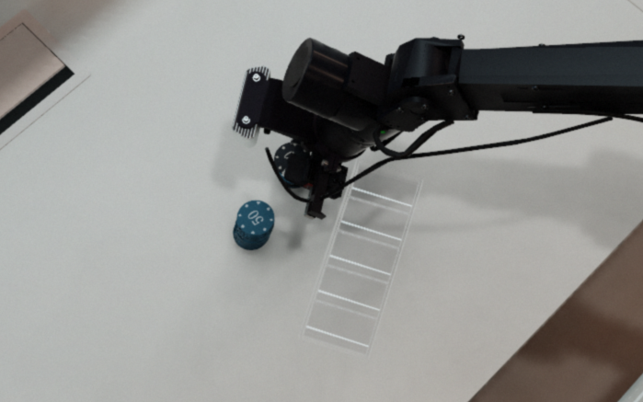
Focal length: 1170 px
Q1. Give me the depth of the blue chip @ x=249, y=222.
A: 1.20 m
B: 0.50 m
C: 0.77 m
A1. A: 1.20 m

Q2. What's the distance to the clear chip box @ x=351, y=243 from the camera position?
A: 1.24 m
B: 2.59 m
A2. A: 1.24 m

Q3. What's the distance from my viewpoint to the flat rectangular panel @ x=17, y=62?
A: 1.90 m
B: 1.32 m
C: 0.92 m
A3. B: 1.32 m

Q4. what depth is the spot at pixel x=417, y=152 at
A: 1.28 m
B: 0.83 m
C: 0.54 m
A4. A: 1.28 m

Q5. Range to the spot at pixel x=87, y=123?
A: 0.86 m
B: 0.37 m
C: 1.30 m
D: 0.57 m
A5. C: 1.30 m

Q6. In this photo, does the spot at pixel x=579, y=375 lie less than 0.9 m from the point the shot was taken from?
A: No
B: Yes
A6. A: No

